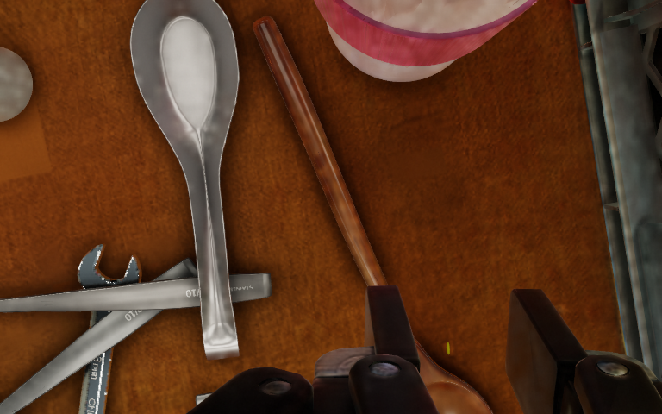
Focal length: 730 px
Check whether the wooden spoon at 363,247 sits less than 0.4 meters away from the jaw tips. Yes
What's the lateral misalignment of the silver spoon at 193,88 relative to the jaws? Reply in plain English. For the silver spoon at 193,88: 0.09 meters to the left.
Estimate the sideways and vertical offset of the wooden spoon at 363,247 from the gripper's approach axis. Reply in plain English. To line the gripper up with the wooden spoon at 363,247 in its own frame, it should move 0.01 meters to the left and 0.03 meters down.
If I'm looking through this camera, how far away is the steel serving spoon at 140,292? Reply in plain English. 0.32 meters, roughly.
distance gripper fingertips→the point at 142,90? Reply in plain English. About 0.20 meters straight-line.
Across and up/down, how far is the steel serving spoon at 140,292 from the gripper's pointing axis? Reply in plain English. Aligning the claw with the steel serving spoon at 140,292 in the gripper's own frame takes 0.11 meters to the left and 0.05 meters down.
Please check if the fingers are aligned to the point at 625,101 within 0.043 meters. No
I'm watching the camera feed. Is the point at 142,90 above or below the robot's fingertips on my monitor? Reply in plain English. The point at 142,90 appears above the robot's fingertips in the picture.
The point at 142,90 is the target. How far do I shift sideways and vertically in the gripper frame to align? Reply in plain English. In the gripper frame, pointing the fingers straight at the point at 142,90 calls for a shift of 0.11 meters to the left and 0.04 meters up.
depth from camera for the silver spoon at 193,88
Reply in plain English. Somewhere near 0.32 meters.
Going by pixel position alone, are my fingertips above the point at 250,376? Yes.
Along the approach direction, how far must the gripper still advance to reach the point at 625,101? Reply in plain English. Something like 0.15 meters.
